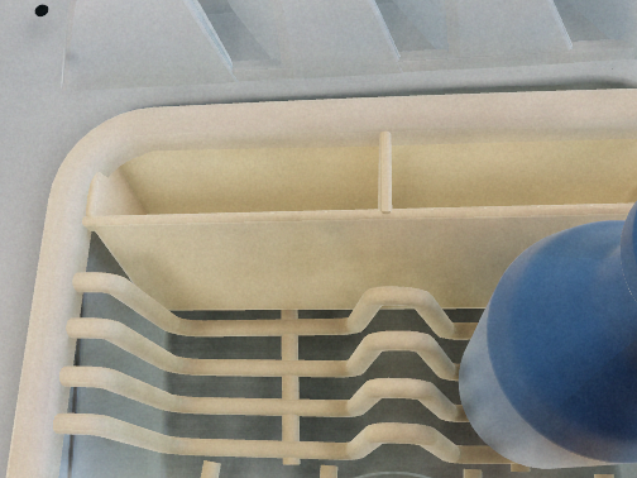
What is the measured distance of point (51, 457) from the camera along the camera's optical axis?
0.437ft

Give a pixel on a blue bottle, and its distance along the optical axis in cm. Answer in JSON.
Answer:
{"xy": [597, 306], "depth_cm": 8.8}

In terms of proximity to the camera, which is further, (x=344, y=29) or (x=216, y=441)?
(x=216, y=441)

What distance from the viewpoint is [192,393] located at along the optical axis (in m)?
0.19

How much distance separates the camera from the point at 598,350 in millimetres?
90

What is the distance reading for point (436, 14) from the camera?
0.15m

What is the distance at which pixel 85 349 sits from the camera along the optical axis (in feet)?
0.50

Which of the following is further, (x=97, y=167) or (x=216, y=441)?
(x=216, y=441)

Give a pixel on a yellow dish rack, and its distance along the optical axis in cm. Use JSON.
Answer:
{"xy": [479, 170], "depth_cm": 15.7}

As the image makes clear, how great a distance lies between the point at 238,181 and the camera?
0.16m

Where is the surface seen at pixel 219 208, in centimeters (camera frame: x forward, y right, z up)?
(17.0, -2.1, 0.7)

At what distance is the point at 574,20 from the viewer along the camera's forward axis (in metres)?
0.16

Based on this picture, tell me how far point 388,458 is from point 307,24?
9.9 centimetres

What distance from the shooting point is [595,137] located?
146 mm

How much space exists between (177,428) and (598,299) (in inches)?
4.99

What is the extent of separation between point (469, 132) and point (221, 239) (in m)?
0.05

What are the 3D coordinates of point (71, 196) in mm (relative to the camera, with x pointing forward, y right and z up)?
(144, -45, 8)
